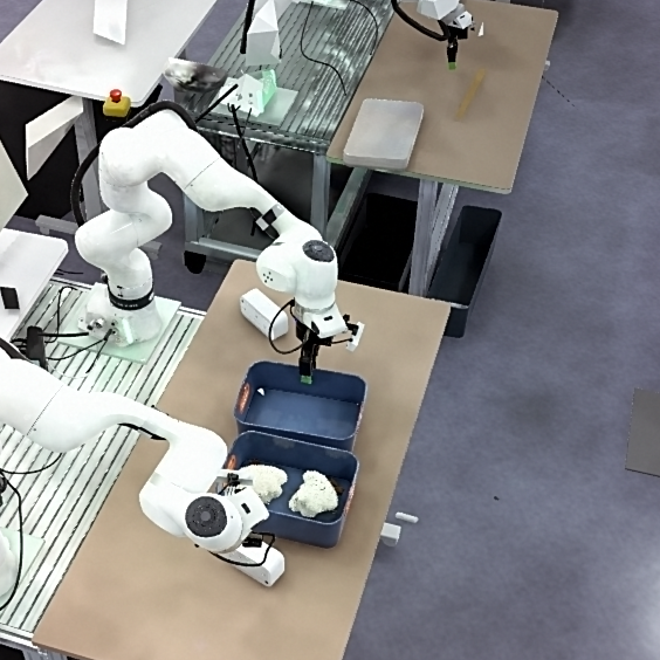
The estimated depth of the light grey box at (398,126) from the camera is three hundred sixty-three centimetres.
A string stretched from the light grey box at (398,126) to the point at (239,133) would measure fifty-three centimetres.
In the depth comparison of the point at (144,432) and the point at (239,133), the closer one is the point at (144,432).
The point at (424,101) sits three hundred eighty-three centimetres from the camera.
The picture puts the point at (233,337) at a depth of two hundred seventy-eight centimetres.
